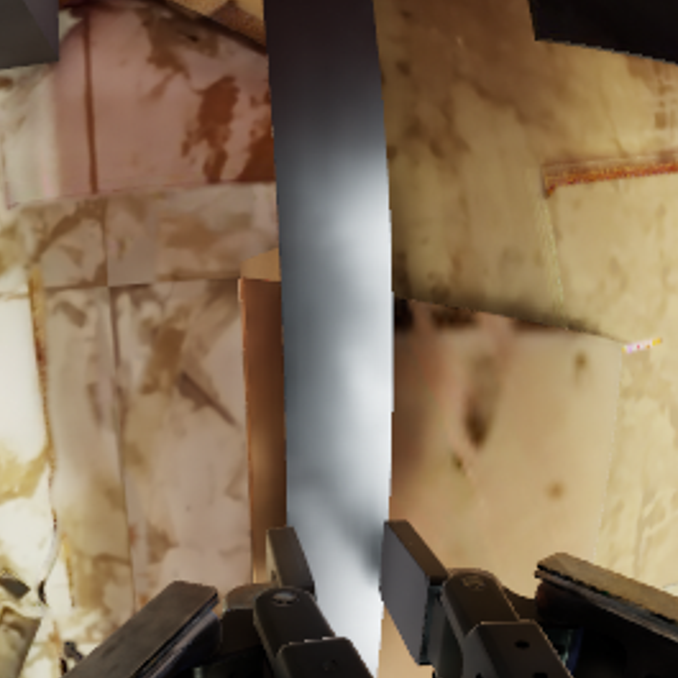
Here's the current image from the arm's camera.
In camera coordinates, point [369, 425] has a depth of 160 mm.
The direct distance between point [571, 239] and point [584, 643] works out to 119 mm.
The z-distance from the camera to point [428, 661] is 131 mm.
